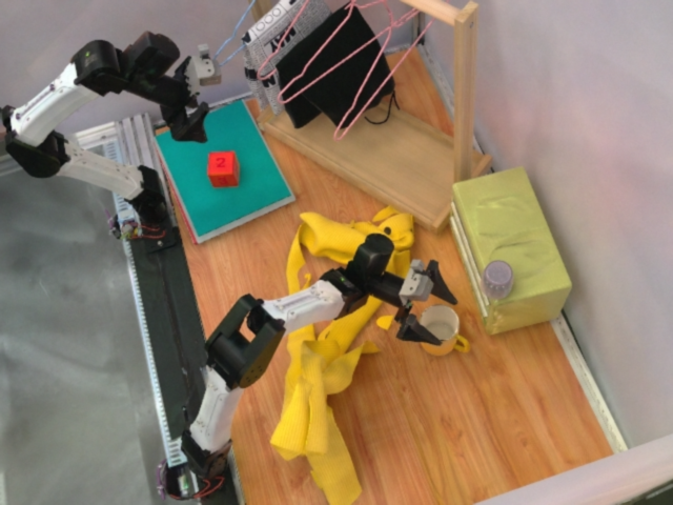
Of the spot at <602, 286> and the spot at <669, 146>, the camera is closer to the spot at <669, 146>.
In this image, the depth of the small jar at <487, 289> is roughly 1.3 m.
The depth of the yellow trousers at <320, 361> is 1.3 m.
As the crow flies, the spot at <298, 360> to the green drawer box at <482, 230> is 0.4 m.
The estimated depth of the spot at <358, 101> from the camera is 1.6 m.
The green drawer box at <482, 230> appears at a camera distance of 1.4 m.
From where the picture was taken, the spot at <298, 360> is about 1.4 m away.
